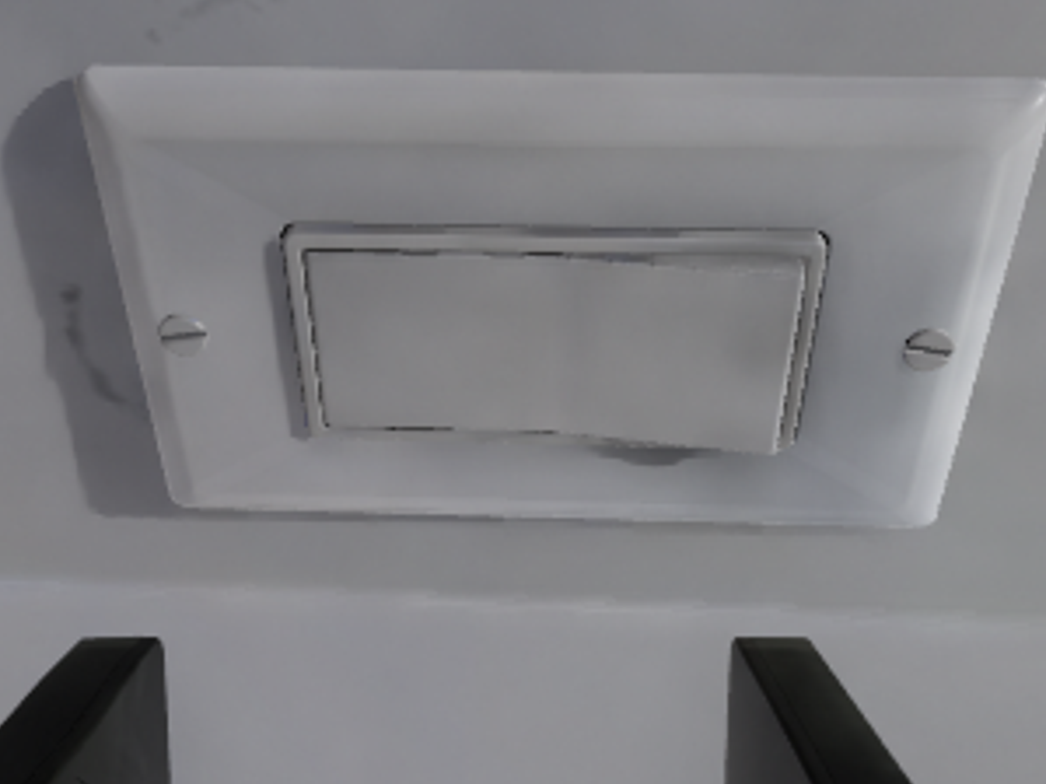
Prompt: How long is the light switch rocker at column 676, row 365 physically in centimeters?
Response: 6.2

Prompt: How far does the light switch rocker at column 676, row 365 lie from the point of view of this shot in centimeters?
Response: 14.6

